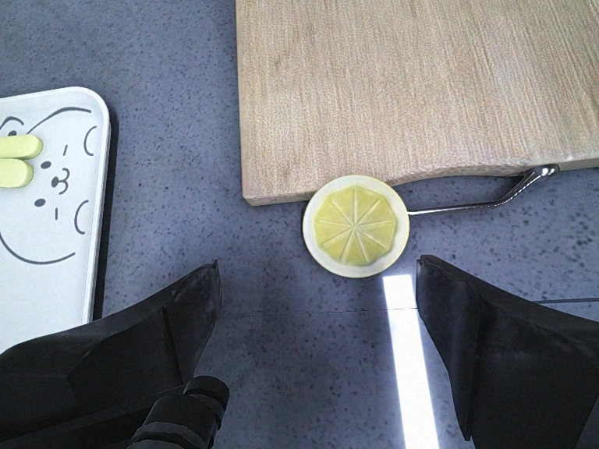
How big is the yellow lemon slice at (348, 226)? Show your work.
True size: about 5.8 cm
Edges: (302, 226), (409, 226)
Apparent size = 409 - 302 = 107 px
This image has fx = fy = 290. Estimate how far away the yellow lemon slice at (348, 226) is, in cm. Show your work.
Distance from the camera = focal length * true size / apparent size = 290 * 5.8 / 107 = 15.7 cm
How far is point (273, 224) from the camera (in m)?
0.179
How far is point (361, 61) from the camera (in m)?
0.181
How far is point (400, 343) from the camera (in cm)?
15.4
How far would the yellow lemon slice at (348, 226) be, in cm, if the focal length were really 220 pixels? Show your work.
Distance from the camera = focal length * true size / apparent size = 220 * 5.8 / 107 = 11.9 cm
